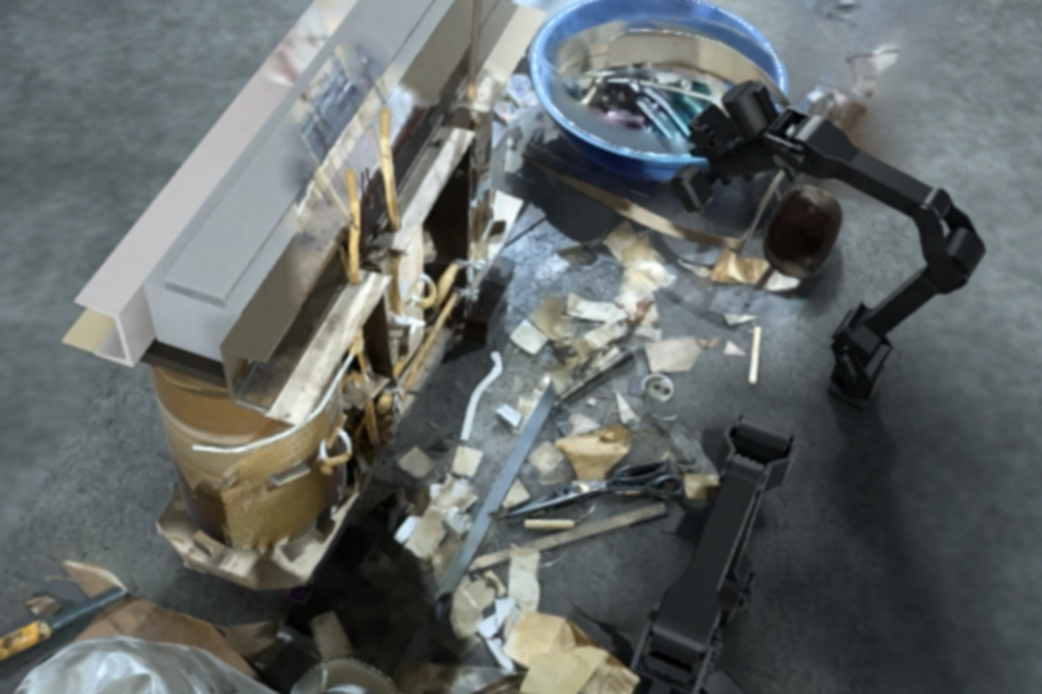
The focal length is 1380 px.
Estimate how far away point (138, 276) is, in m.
1.417
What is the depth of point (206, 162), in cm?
153.4
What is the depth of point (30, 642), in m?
1.765
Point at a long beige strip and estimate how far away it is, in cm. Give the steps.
Location: (507, 555)
Edge pixels: (471, 565), (665, 507)
Size in the image = √((665 - 471)² + (565 - 507)²) = 202 px
Physical size ≈ 29.1 cm
Distance = focal length · physical size / size in the image = 1380 · 29.1 / 202 = 198.8 cm
